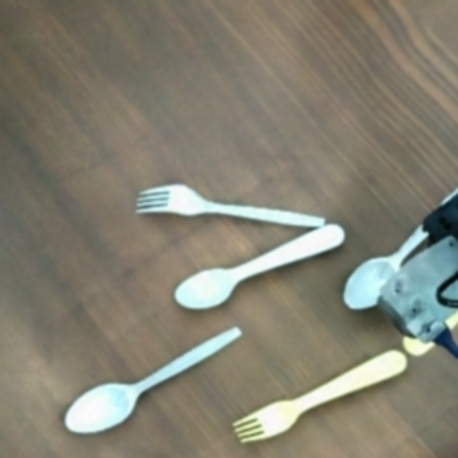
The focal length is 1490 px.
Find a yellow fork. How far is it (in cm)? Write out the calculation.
Pixel: (286, 413)
Opposite edges: (239, 436), (402, 355)
Span in pixels = sqrt((402 - 239)^2 + (436 - 355)^2) = 182 px
True span: about 15.5 cm
Distance from the camera = focal length * true span / span in pixels = 1490 * 15.5 / 182 = 126.9 cm
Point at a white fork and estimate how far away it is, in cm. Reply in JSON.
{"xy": [191, 202], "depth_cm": 130.8}
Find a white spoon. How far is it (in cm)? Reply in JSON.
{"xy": [96, 401], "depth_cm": 123.9}
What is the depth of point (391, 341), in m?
1.270
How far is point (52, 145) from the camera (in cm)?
134.0
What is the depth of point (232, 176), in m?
1.331
